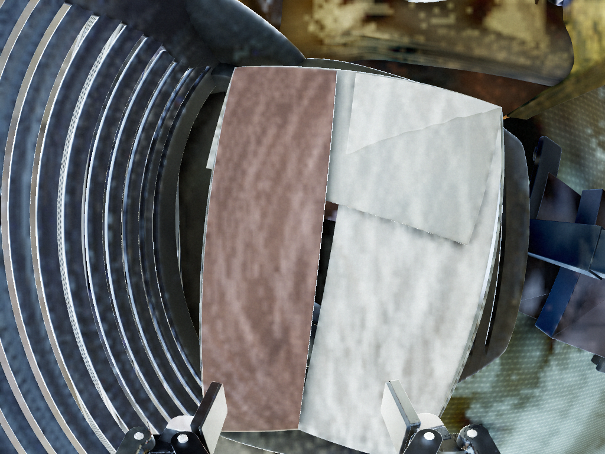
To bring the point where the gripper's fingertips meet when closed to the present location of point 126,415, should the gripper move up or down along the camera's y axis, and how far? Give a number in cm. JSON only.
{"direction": "down", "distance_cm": 8.4}

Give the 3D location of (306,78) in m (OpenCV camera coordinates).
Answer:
(0.003, -0.107, 0.175)

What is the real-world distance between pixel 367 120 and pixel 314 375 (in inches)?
7.85

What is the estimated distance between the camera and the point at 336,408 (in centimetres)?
19.6

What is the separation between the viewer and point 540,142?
21.26 inches

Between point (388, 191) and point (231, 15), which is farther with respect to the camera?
point (231, 15)

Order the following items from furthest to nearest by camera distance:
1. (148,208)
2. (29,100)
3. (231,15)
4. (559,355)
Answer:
(559,355)
(148,208)
(231,15)
(29,100)

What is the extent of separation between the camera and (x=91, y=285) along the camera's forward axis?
0.194 m

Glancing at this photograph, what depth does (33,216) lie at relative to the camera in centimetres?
22.8

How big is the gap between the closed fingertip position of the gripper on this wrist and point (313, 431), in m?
0.120

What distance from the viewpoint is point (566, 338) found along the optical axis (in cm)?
45.6

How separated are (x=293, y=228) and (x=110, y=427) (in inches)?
9.65

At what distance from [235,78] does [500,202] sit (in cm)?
22.2

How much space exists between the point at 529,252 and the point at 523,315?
331 mm

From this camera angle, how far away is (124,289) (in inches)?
9.10

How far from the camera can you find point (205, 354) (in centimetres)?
20.7

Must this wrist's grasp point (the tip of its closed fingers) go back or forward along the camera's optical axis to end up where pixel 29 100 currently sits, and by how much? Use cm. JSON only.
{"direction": "back", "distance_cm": 3.2}

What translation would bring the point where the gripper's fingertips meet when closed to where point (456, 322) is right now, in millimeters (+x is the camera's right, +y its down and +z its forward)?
(112, -22, 32)

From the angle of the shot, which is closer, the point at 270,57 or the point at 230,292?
the point at 230,292

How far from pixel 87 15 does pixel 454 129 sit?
0.274m

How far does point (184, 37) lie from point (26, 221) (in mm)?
210

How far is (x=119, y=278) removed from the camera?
8.96 inches

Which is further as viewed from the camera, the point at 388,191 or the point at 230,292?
the point at 230,292

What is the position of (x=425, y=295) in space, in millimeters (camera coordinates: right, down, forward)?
(87, 49, 174)

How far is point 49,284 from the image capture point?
5.86 inches

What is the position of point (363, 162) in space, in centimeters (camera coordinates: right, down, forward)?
(4.0, -4.3, 17.3)

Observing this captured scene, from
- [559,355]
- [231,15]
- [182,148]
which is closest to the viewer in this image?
[231,15]
